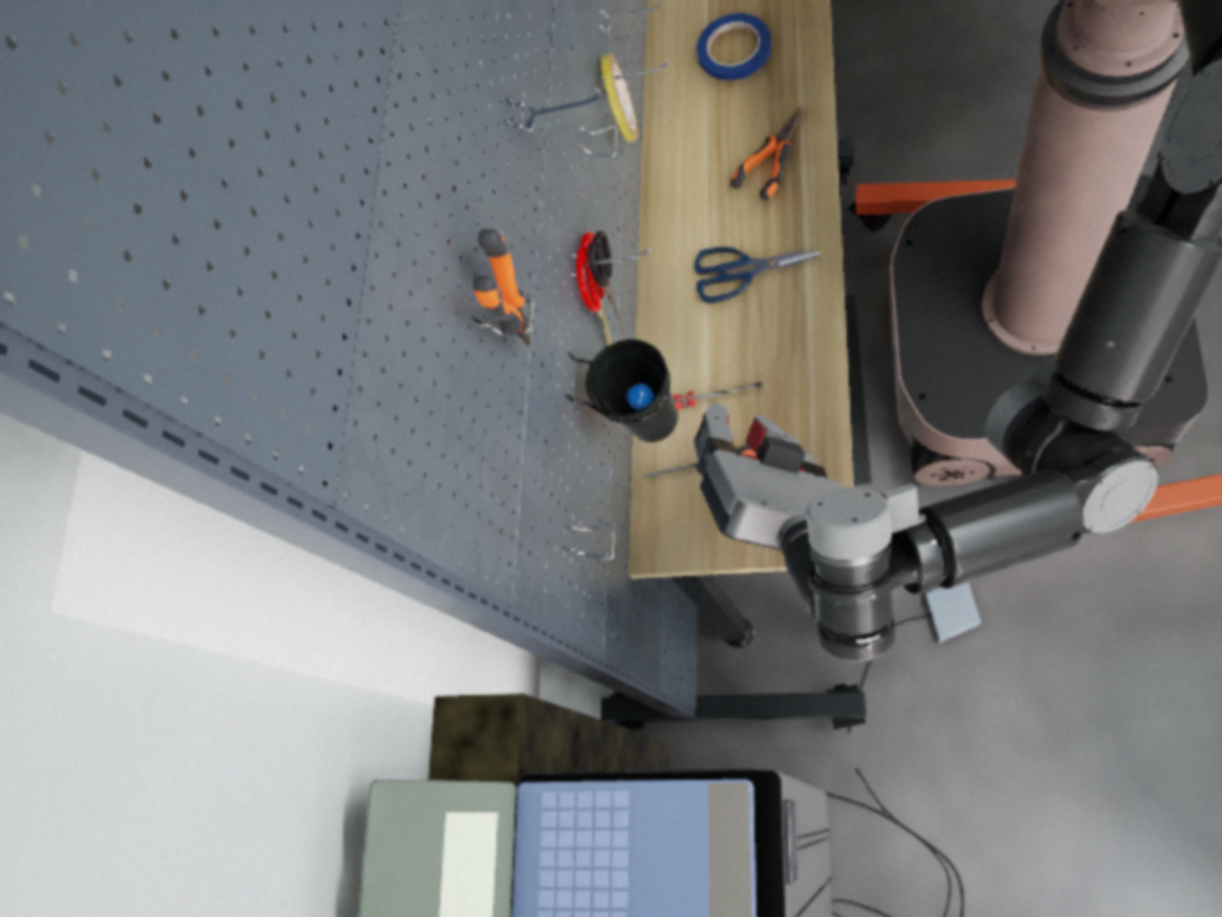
Measured point to point, the dark blue handled scissors @ [744, 260] and the blue tape roll @ [735, 71] are 1 ft apart.
A string stretched from the black cup holder @ [616, 369] to the black box @ [780, 876] would measure 2 ft.
